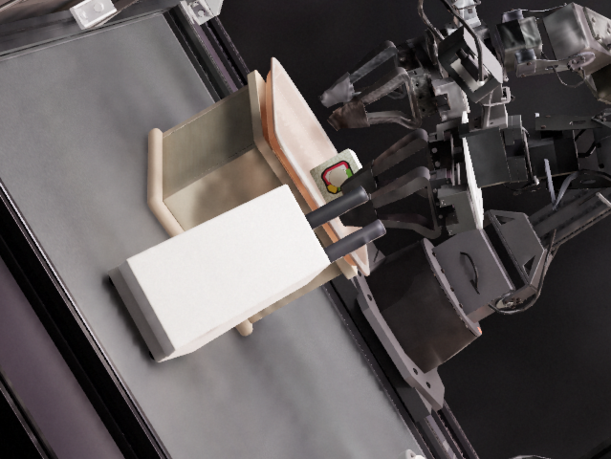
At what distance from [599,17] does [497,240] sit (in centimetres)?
57.8

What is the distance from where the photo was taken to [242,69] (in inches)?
82.38

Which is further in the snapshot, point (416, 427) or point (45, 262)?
point (416, 427)

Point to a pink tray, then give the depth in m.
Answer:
(304, 151), 1.555 m

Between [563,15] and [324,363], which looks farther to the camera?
[324,363]

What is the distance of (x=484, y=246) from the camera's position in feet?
6.488

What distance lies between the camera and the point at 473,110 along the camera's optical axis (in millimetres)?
2120

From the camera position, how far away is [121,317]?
1.246 metres

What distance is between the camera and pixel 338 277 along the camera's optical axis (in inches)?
75.52

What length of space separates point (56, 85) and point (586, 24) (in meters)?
0.497

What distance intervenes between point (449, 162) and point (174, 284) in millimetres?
271

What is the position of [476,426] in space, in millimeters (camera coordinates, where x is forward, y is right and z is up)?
(2205, 207, -239)

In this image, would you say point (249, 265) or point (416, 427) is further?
point (416, 427)

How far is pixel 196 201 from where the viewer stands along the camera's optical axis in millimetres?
1464

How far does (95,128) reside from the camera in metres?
1.437

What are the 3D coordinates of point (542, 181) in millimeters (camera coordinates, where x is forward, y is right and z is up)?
(1436, 188, 38)

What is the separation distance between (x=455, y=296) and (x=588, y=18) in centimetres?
44.7

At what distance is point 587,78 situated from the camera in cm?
165.6
